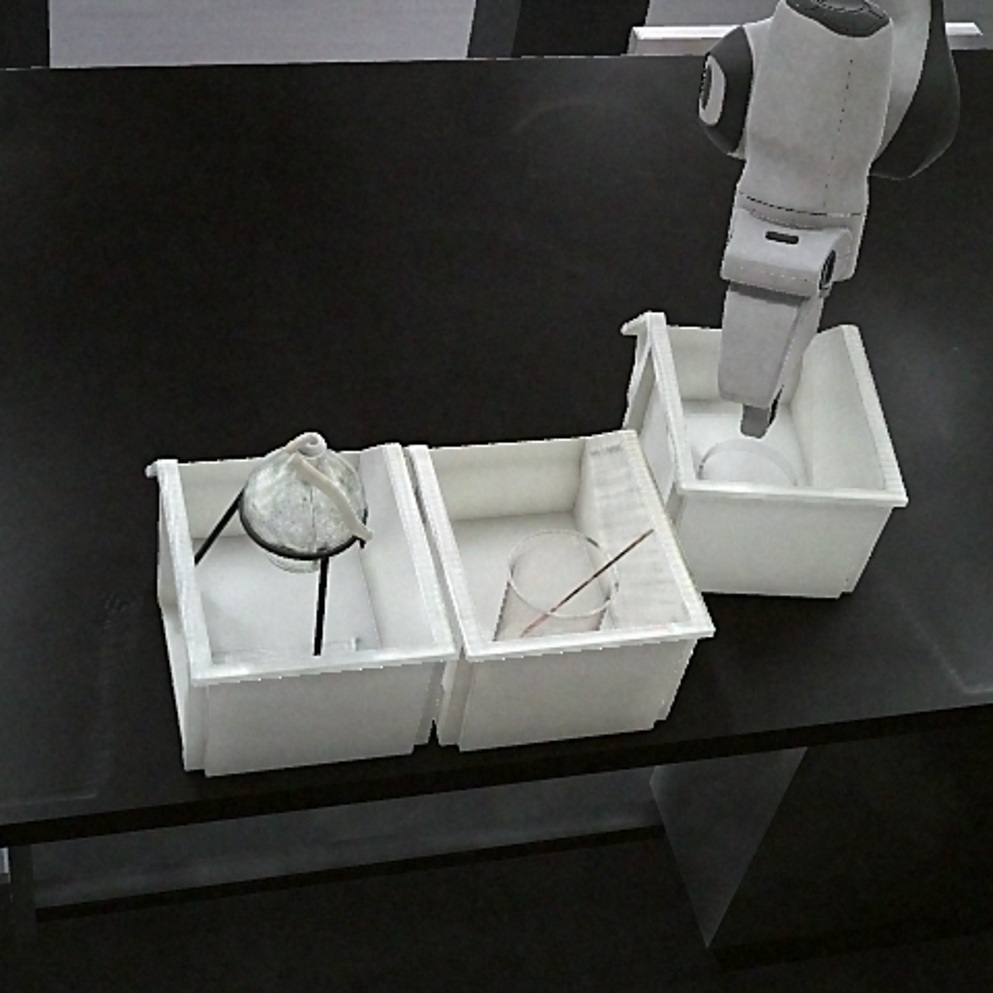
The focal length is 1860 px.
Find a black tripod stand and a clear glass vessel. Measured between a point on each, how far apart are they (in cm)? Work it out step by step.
Black tripod stand: pixel (325, 569), depth ≈ 113.5 cm
Clear glass vessel: pixel (290, 499), depth ≈ 111.1 cm
Offset across the image ≈ 4.7 cm
Depth offset = 113.5 - 111.1 = 2.4 cm
Distance = sqrt(offset across the image^2 + depth offset^2) = sqrt(4.7^2 + 2.4^2) = 5.3 cm
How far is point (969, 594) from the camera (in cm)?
135.8
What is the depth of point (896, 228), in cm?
164.2
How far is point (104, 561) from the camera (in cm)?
126.4
